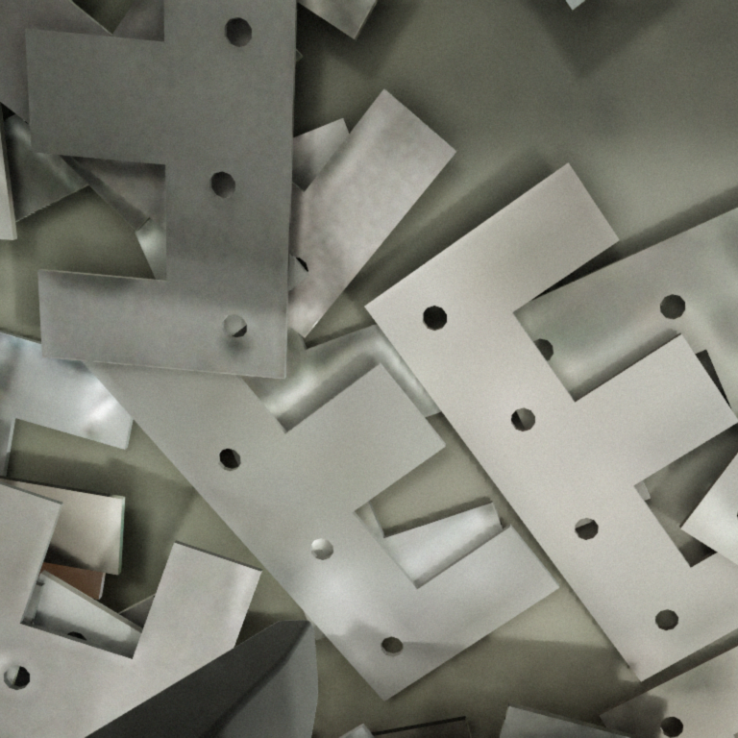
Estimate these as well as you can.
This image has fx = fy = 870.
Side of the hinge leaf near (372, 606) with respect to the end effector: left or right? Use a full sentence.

In this image, the hinge leaf near (372, 606) sits on the gripper's left.

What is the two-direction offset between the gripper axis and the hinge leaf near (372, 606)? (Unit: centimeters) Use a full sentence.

The alignment correction needed for the hinge leaf near (372, 606) in the gripper's frame is 3.2 centimeters to the left and 3.3 centimeters down.

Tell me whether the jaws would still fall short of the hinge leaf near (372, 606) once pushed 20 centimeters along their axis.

nope

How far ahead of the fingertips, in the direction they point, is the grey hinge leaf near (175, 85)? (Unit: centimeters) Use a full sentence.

The fingertips would draw even with the grey hinge leaf near (175, 85) after a forward move of 7.0 centimeters.

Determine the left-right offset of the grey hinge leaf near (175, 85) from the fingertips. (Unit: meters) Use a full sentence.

The lateral shift required before the jaws line up with the grey hinge leaf near (175, 85) is 0.065 meters to the left.

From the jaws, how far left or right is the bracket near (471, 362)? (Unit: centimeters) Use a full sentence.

The arm's lateral step to align the jaws with the bracket near (471, 362) is 1.1 centimeters to the left.

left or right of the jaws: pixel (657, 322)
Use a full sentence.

Horizontally, pixel (657, 322) is offset from the gripper to the right.

